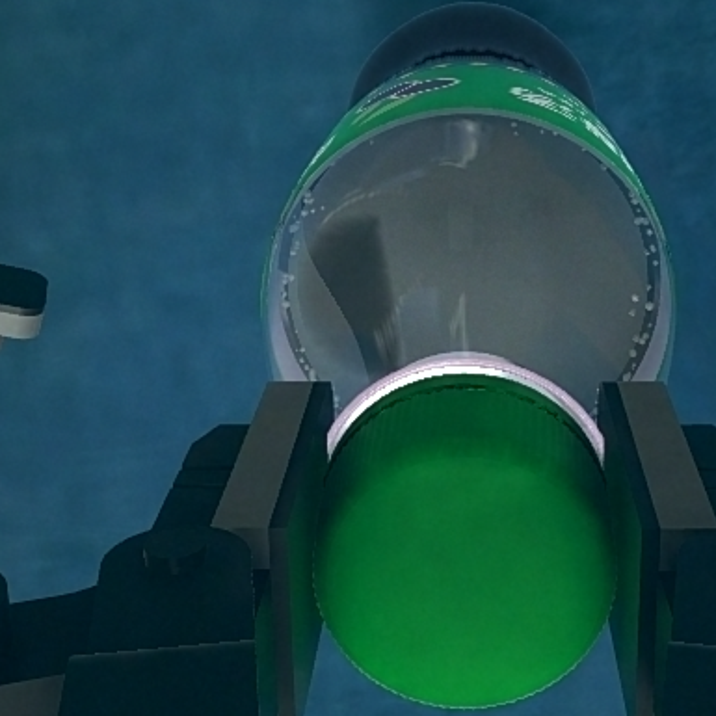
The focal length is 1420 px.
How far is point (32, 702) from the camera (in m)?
0.11
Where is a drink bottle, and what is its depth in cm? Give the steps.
Location: (460, 129)
Edge pixels: (275, 230), (663, 235)
Size in the image = sqrt((663 - 275)^2 + (235 - 230)^2) = 388 px
Physical size ≈ 5.5 cm
Distance from the camera = focal length * physical size / size in the image = 1420 * 5.5 / 388 = 20.1 cm
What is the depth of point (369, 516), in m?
0.13
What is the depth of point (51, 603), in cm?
11.7
